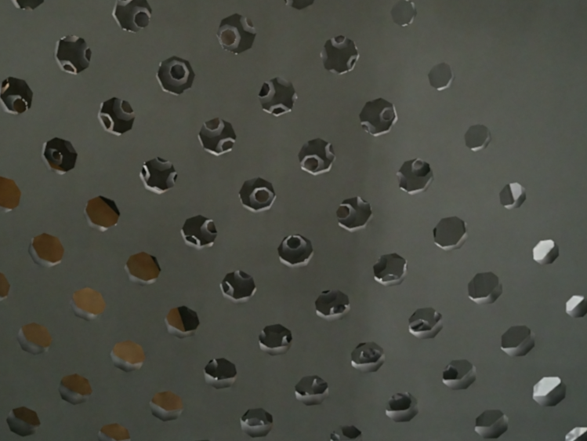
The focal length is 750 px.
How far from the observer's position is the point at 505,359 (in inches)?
2.06

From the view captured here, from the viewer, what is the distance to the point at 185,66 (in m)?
0.109

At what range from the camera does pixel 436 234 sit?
118mm

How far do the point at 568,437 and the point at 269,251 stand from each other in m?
0.124

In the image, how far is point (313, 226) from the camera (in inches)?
1.94

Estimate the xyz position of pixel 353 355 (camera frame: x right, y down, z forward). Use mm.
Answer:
(10, 22, 123)

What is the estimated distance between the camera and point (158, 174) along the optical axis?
0.372ft

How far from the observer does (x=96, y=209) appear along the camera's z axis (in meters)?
0.109

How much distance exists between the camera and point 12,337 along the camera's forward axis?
0.051 metres

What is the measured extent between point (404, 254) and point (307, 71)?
1.4 centimetres

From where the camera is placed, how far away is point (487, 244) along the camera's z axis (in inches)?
1.97

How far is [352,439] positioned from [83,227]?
89mm

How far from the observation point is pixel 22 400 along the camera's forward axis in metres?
0.052

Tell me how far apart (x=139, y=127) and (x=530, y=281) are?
0.091ft

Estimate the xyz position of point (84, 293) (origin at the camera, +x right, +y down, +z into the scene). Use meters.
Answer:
(-0.025, 0.009, 0.087)

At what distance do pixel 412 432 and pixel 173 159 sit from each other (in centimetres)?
2.6

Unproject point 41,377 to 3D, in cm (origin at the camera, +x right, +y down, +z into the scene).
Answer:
(-1.8, 1.1, 5.1)
